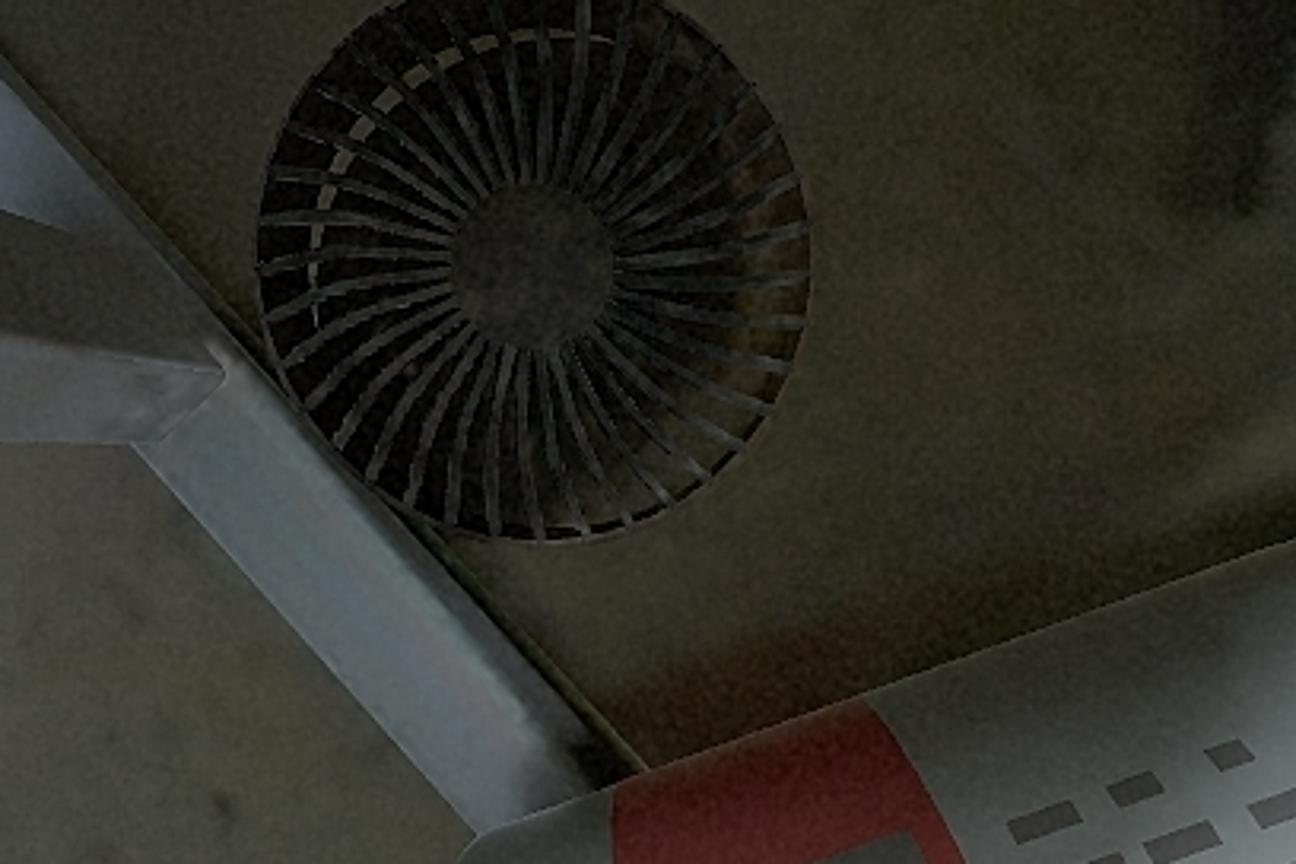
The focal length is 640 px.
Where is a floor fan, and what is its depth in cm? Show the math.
Location: (643, 347)
Edges: (250, 257), (819, 257)
Apparent size = 819 - 250 = 569 px
True size ≈ 20.9 cm
Depth = focal length * true size / apparent size = 640 * 20.9 / 569 = 23.5 cm
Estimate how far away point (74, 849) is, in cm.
33.6
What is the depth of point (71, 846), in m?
0.34
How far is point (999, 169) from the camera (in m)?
0.29
